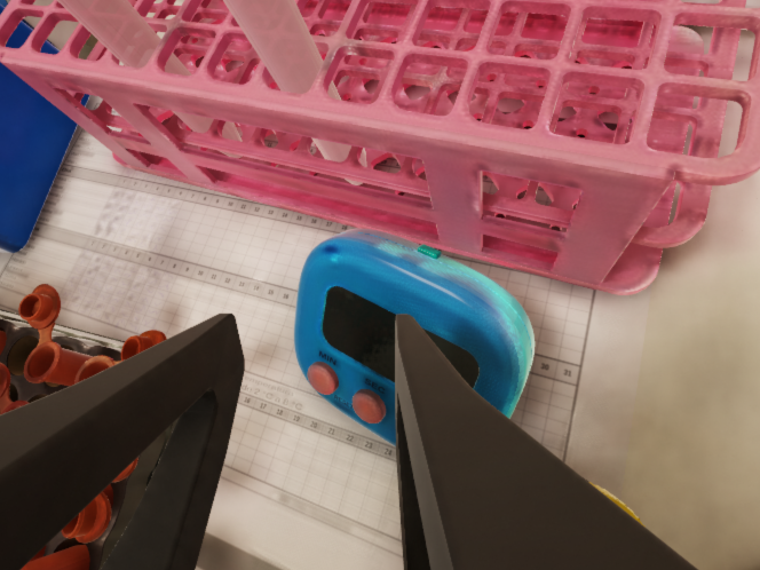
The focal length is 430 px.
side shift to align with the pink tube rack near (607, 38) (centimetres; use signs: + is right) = +10.2
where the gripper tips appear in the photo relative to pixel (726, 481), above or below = above
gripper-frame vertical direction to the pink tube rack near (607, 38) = up
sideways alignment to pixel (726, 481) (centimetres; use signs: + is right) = +11.1
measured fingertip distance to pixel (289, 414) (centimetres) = 8.3
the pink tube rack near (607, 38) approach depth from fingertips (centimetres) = 12.6
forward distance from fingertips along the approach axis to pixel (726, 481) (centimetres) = 0.7
